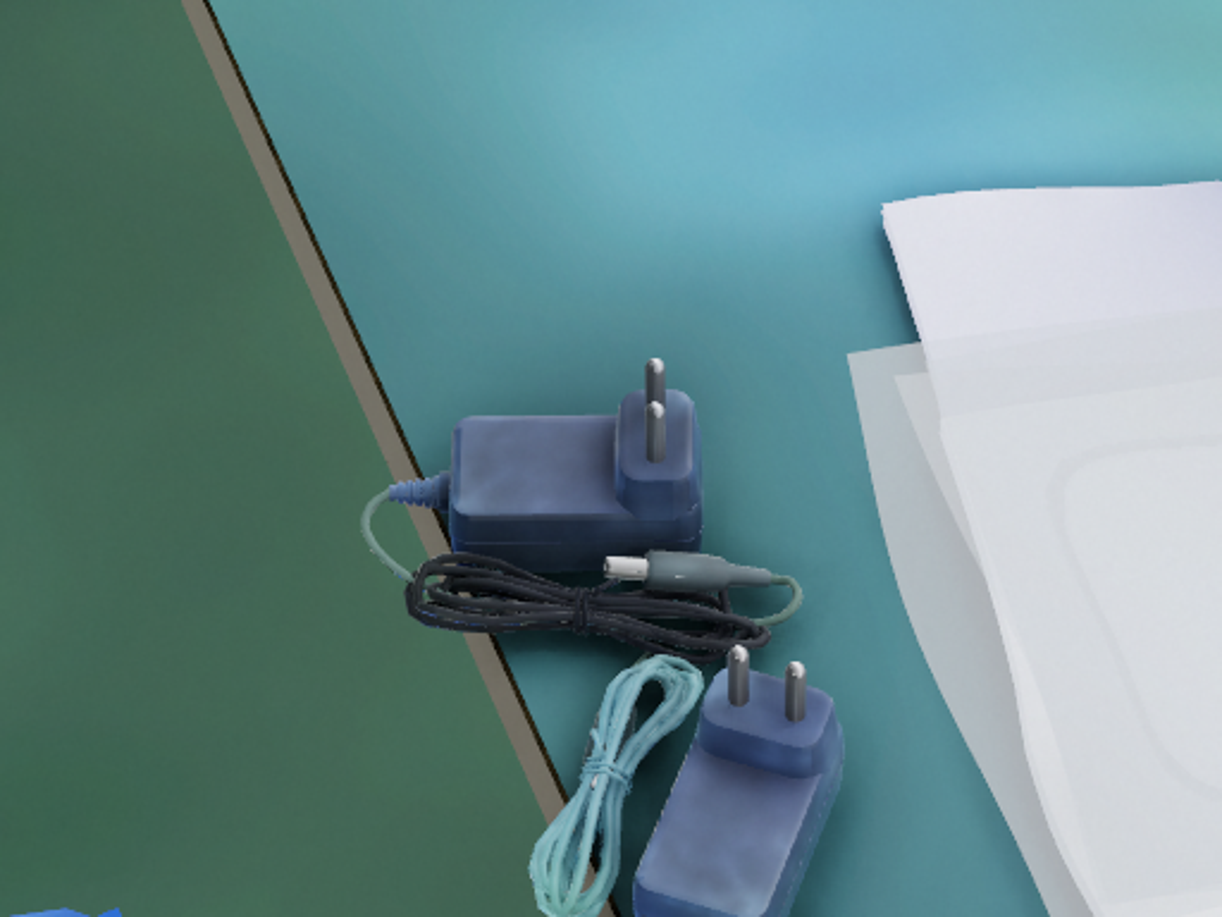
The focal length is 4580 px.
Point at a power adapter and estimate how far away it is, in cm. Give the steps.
Pixel: (619, 526)
Endpoints: (444, 630), (703, 480)
Apparent span = sqrt((703 - 444)^2 + (630 - 480)^2) = 299 px
Physical span: about 7.3 cm
Distance = focal length * physical span / apparent span = 4580 * 7.3 / 299 = 111.8 cm
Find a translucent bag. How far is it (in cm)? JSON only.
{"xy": [934, 514], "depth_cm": 112.8}
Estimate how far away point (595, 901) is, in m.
1.072
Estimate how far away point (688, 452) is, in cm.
111.8
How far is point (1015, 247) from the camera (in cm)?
119.5
